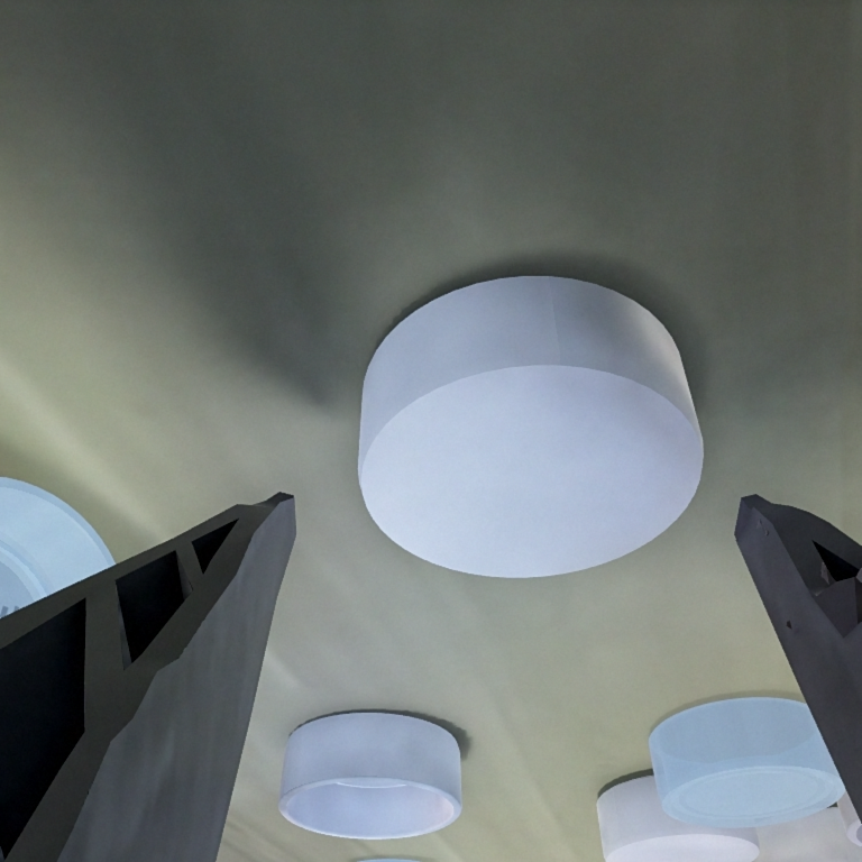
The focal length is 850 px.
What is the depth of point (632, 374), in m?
0.073
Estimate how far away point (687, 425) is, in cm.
7.7
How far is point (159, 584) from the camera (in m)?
0.066
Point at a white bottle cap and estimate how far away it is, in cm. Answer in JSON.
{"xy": [494, 457], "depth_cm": 8.0}
